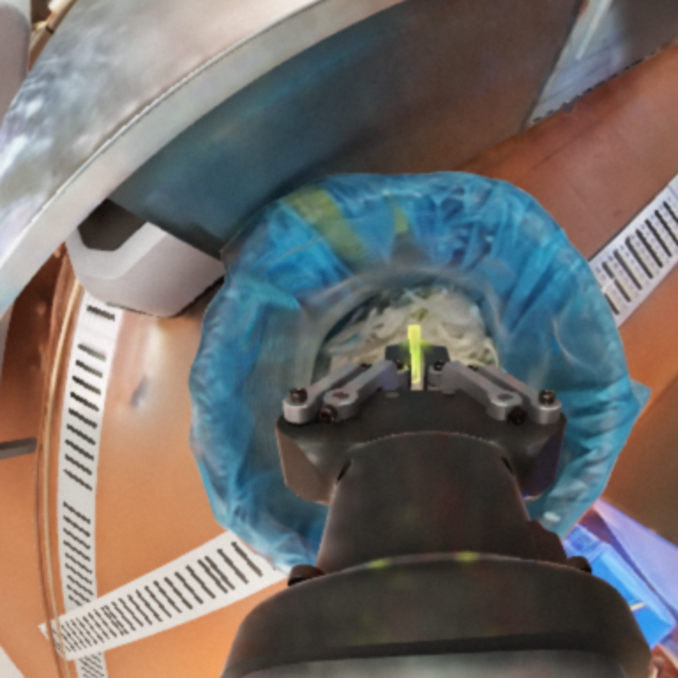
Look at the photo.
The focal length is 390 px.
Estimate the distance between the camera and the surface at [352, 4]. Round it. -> 22 centimetres
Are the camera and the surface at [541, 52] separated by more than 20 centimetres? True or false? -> true
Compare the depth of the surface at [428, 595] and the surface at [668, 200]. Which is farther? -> the surface at [668, 200]
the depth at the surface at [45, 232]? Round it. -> 25 centimetres
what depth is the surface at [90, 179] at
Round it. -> 24 centimetres
